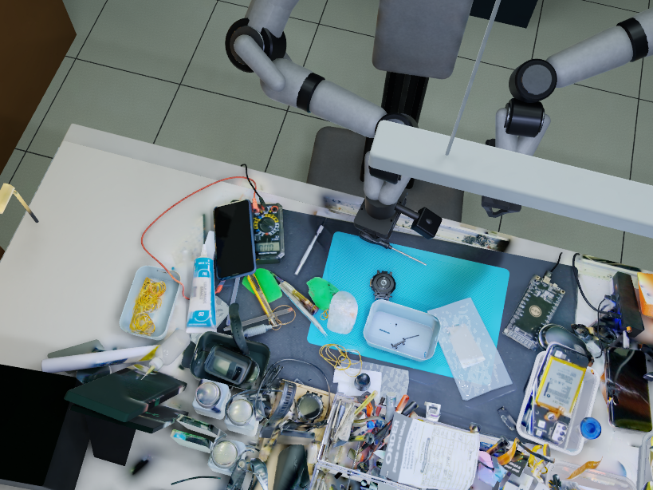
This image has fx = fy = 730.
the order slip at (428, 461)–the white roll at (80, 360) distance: 0.6 m
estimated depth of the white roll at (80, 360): 1.3 m
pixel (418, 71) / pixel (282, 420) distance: 0.7 m
